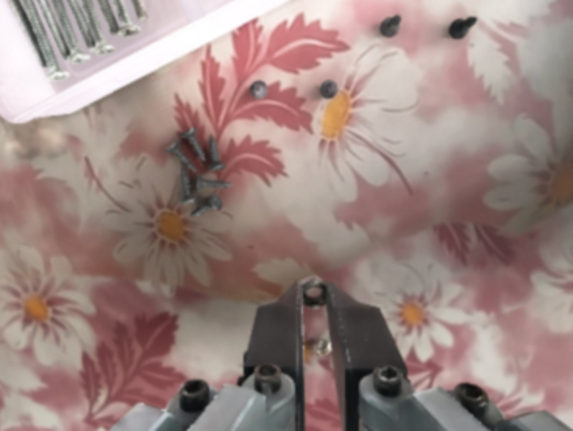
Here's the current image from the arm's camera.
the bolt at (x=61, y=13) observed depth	14.5 cm
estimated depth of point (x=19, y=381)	19.9 cm
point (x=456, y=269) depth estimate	17.5 cm
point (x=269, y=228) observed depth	17.3 cm
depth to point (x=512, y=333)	18.2 cm
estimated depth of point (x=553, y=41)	15.0 cm
